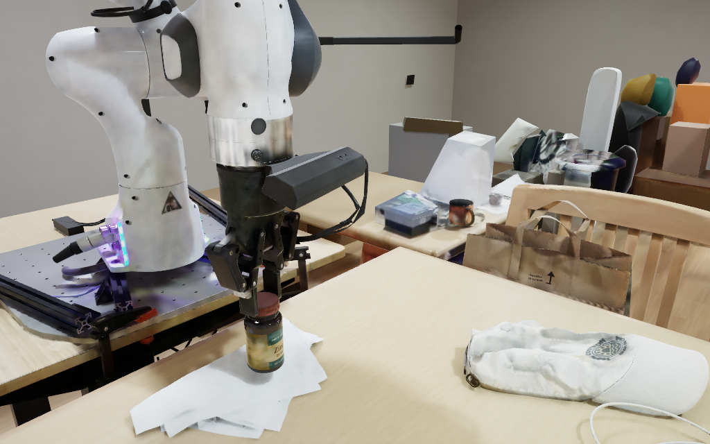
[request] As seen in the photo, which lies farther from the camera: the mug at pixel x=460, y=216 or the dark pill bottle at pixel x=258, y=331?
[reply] the mug
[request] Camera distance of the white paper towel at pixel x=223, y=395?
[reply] 62.7 centimeters
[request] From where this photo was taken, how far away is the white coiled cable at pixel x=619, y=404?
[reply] 59.0 centimeters
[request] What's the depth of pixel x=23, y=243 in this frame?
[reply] 113.6 centimeters
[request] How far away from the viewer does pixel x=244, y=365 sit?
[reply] 67.1 centimeters
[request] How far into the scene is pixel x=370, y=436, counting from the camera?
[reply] 58.2 centimeters
